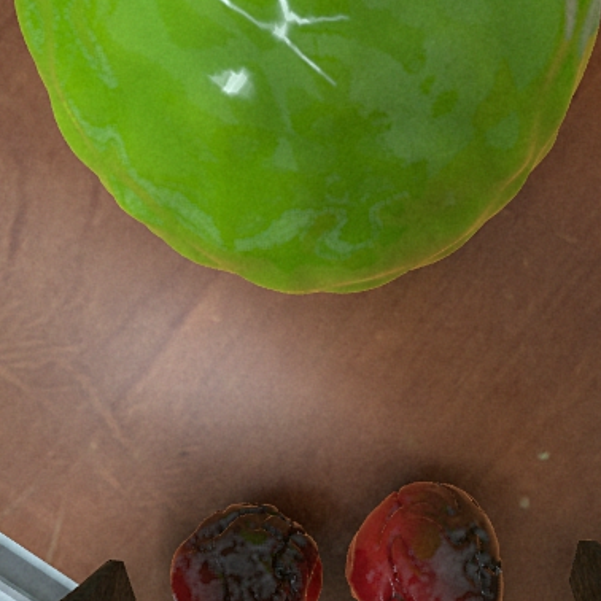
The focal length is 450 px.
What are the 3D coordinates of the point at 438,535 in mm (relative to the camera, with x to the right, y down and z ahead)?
(25, 43, 79)

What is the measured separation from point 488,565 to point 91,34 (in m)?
0.095

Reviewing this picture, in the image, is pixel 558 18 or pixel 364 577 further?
pixel 364 577

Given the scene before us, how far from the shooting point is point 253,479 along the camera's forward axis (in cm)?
10.7

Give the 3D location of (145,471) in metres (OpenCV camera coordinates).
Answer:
(-0.035, 0.040, 0.109)

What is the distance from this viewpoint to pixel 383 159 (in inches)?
1.58

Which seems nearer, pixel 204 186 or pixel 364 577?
pixel 204 186

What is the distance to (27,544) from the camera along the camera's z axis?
0.112m

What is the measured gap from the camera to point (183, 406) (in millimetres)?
107

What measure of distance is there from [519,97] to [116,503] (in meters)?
0.114

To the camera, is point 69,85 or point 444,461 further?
point 444,461

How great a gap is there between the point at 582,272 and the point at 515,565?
72mm

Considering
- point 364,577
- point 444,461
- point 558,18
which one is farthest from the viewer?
point 444,461

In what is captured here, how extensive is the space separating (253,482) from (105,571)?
0.106 feet

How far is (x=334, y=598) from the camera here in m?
0.107

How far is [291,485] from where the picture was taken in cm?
10.6

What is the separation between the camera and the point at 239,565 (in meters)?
0.086

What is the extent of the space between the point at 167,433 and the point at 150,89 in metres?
0.085

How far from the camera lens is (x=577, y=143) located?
0.097m

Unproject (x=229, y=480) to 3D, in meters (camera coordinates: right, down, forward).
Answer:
(-0.016, 0.042, 0.107)

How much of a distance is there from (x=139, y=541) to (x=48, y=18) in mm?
106

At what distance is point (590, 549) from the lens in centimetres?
8.0

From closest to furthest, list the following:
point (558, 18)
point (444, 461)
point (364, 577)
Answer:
point (558, 18), point (364, 577), point (444, 461)
